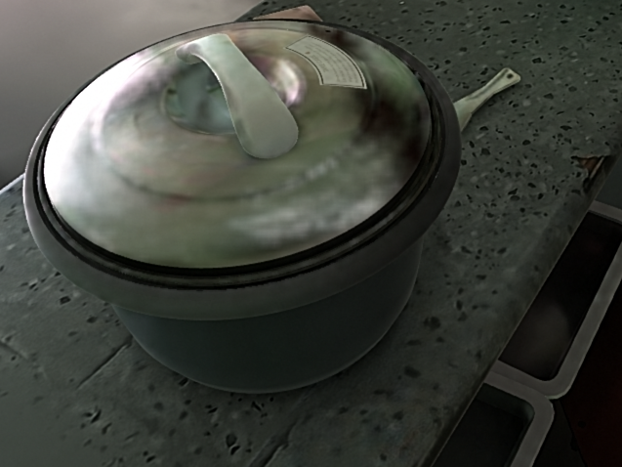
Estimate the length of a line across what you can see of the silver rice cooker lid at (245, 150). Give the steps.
True span ≈ 27.5 cm
Opposite edges: (39, 192), (438, 112)
Span in pixels = √((438 - 39)² + (192 - 112)²) = 407 px
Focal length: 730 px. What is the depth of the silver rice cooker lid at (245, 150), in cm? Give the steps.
Depth = focal length · true span / span in pixels = 730 · 27.5 / 407 = 49.3 cm
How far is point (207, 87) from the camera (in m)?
0.534
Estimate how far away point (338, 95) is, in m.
0.504
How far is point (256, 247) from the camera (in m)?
0.430
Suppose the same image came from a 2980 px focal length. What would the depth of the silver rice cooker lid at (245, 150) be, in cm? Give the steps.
Depth = focal length · true span / span in pixels = 2980 · 27.5 / 407 = 201.4 cm
